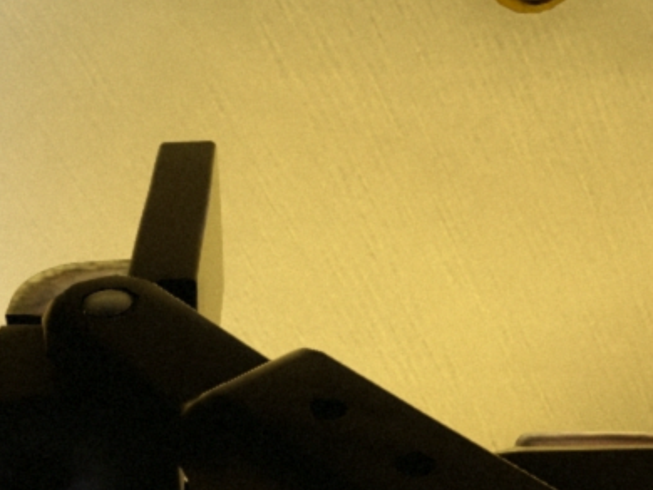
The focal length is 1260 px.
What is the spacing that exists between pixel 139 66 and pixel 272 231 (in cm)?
4.6

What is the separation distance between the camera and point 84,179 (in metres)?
0.262

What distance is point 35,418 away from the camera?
0.111 meters

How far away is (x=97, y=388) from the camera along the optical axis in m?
0.108

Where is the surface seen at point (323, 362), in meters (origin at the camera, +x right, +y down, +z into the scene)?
(0.000, 0.009, 0.099)

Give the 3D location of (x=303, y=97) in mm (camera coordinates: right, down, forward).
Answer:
(-5, -30, 254)

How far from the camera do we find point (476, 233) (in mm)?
271

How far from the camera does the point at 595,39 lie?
0.249 metres

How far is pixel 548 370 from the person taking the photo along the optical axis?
290 millimetres

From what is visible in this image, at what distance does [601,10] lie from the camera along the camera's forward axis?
247mm

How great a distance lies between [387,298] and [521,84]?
0.057 meters

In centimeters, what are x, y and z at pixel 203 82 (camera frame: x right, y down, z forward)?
(-2.5, -3.3, 25.2)

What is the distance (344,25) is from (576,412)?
0.111 m

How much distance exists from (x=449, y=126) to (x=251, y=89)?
0.135 ft

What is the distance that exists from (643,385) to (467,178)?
70 millimetres

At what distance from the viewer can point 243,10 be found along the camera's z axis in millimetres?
245

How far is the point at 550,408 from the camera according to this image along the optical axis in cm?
29.5

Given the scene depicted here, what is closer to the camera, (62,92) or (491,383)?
(62,92)

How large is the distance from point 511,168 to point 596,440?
0.165m
